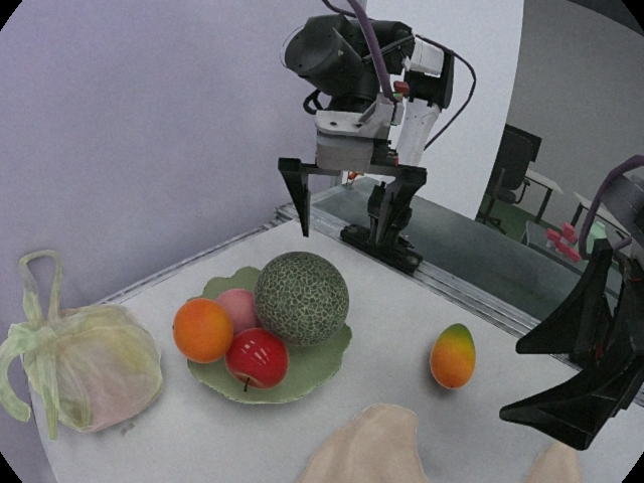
distance from the red fake fruit seen at (251, 349) to the dark green round fruit seen at (295, 295) is roughly 7.8 centimetres
The estimated depth of the oval fake produce seen at (455, 338) from the camera is 33.4 centimetres.
The real-world width of the dark green round fruit seen at (295, 295) is close to 11.3 centimetres.
Straight-line distance, the oval fake produce seen at (455, 338) to the orange fake fruit seen at (208, 334): 32.6 centimetres.
The orange fake fruit seen at (208, 334) sits 24.4 centimetres from the camera.
